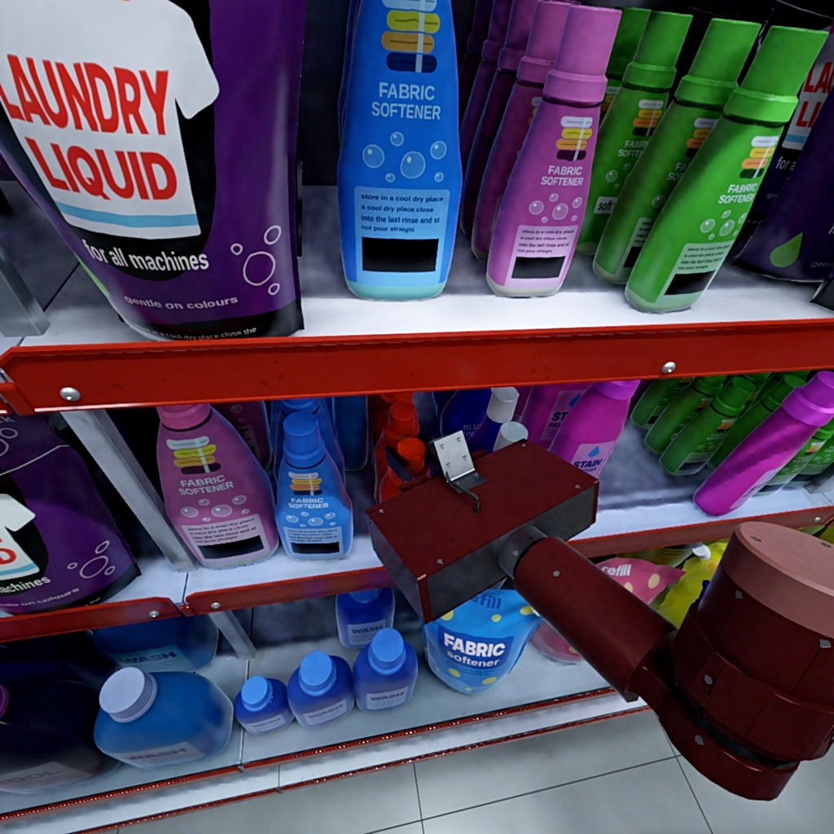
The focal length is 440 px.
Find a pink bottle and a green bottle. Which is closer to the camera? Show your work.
Pink bottle: pixel (223, 475), depth ≈ 39.5 cm
Green bottle: pixel (686, 454), depth ≈ 61.9 cm
Compare the depths: 39.5 < 61.9
Closer to the camera: pink bottle
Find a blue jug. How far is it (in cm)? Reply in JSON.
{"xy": [138, 707], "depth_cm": 48.8}
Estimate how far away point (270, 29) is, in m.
0.166
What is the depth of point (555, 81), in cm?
25.5
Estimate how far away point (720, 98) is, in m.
0.282
